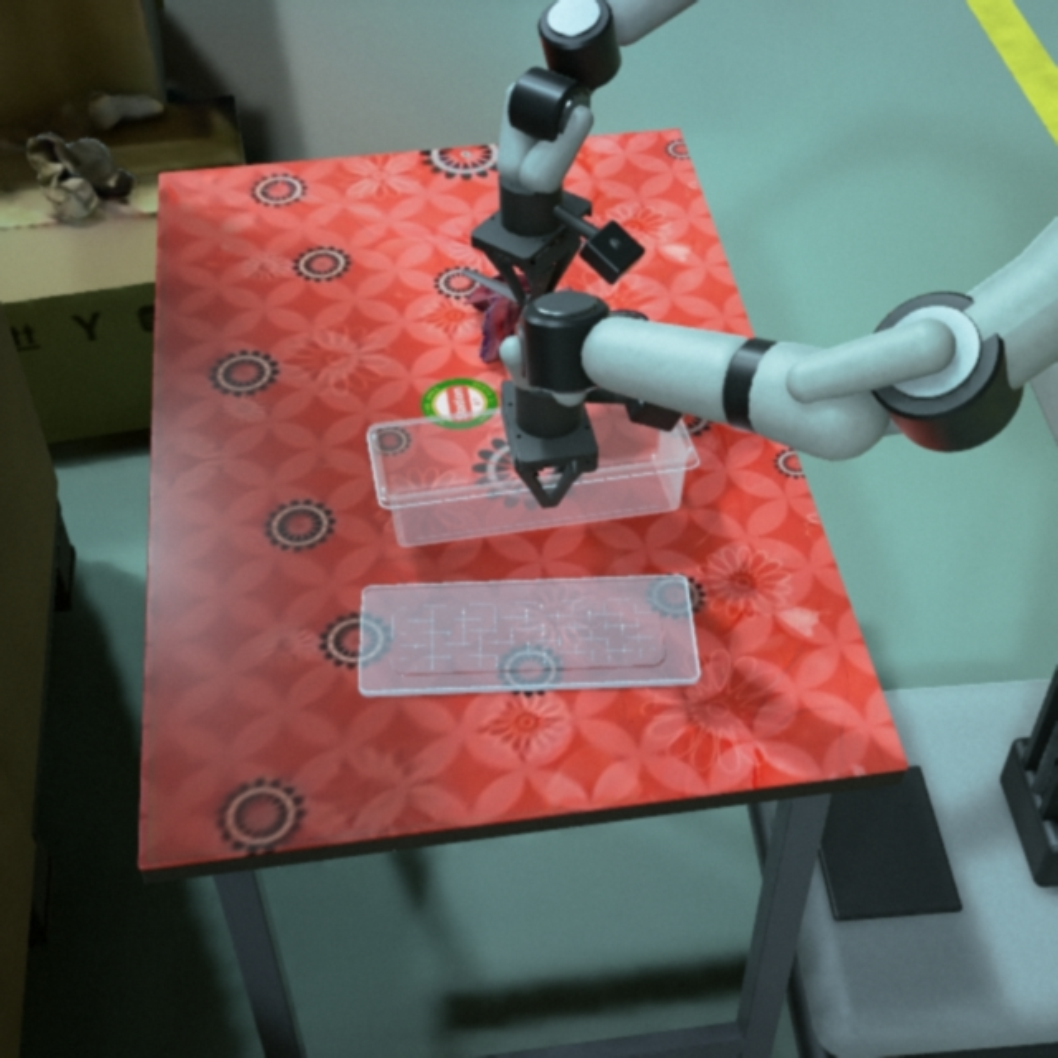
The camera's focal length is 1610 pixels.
From one end to the other, the clear plastic lid is roughly 29 centimetres.
Of the clear plastic lid and the crumpled rag at (78,167), the shallower in depth is the clear plastic lid.
The 3D distance between the clear plastic lid at (602,642) and the crumpled rag at (78,167) comes to 158 centimetres.
